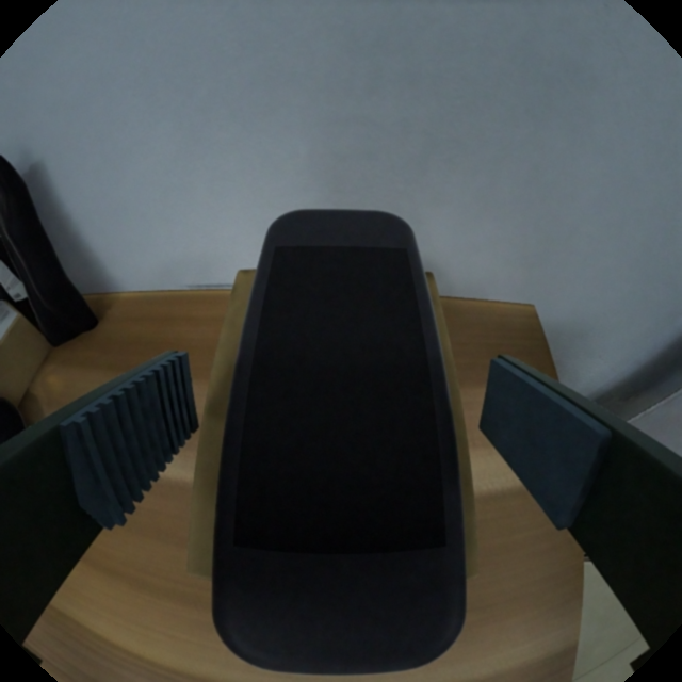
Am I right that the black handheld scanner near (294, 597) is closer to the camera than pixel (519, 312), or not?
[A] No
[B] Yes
B

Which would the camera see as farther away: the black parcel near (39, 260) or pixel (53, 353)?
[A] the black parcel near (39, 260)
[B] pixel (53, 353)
B

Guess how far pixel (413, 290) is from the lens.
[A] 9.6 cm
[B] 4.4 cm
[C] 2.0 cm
A

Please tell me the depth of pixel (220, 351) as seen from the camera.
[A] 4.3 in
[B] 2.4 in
A

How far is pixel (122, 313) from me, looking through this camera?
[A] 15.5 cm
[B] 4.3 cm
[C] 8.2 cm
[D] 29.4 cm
D

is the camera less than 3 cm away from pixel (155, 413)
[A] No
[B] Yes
A

